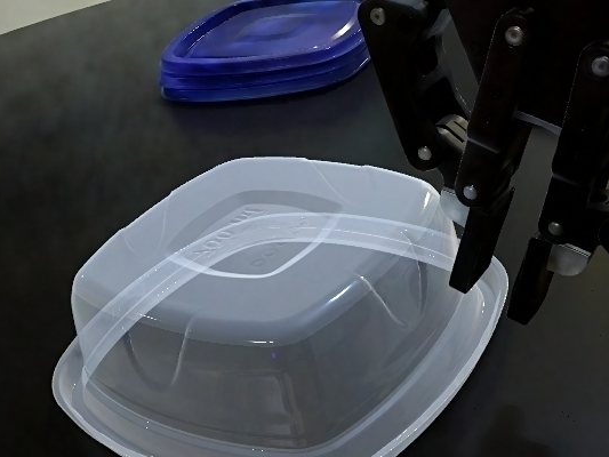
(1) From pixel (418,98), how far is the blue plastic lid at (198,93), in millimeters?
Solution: 399
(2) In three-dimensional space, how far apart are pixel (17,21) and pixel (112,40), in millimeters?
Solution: 563
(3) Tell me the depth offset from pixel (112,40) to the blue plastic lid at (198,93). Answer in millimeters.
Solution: -208
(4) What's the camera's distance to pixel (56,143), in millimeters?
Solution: 640
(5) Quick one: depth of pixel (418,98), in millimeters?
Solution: 273
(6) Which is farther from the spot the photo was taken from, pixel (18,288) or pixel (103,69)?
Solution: pixel (103,69)
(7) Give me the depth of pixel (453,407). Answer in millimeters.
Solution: 321
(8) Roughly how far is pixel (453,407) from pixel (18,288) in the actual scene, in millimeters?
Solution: 255
